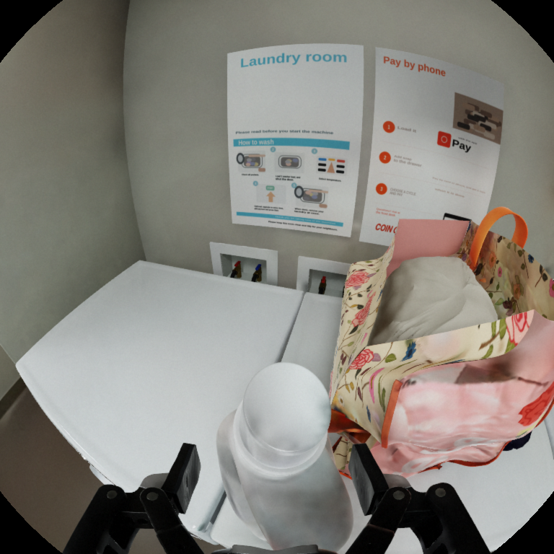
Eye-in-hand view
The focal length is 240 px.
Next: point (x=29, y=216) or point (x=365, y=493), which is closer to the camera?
Point (x=365, y=493) is closer to the camera.
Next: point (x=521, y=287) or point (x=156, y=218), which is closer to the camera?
Point (x=521, y=287) is closer to the camera.
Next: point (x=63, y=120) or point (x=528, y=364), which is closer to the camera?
Point (x=528, y=364) is closer to the camera.
